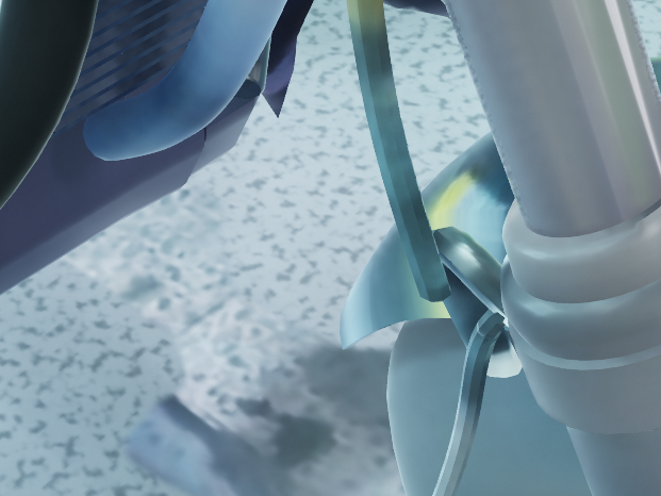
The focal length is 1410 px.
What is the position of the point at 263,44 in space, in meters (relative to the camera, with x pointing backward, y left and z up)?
(-0.556, 0.026, 0.080)

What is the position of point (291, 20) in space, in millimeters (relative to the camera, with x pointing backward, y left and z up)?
(-777, 22, 125)

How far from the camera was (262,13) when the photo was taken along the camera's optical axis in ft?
1.747

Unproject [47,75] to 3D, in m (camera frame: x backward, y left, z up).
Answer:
(-0.529, 0.106, 0.065)

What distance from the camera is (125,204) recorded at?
0.837 meters

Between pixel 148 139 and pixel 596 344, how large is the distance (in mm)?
374

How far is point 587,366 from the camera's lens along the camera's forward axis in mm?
304

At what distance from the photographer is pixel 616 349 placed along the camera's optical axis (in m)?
0.298

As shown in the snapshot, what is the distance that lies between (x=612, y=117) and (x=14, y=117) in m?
0.305

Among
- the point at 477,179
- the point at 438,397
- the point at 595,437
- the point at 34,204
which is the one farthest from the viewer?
the point at 34,204

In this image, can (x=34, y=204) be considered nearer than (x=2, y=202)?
No

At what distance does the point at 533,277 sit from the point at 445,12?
418 mm

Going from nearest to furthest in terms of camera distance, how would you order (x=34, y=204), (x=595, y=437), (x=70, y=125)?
(x=595, y=437) < (x=70, y=125) < (x=34, y=204)

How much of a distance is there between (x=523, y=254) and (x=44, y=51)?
273 millimetres

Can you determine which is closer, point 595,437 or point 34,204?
point 595,437

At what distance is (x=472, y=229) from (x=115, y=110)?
26.9 centimetres

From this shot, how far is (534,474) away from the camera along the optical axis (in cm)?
50.2

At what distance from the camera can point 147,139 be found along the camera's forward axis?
64.0 cm

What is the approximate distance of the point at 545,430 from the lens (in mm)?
468

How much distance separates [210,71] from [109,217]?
287mm

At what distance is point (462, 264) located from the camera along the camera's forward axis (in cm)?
37.9

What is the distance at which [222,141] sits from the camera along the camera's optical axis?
0.870m

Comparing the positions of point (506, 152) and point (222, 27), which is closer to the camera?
point (506, 152)
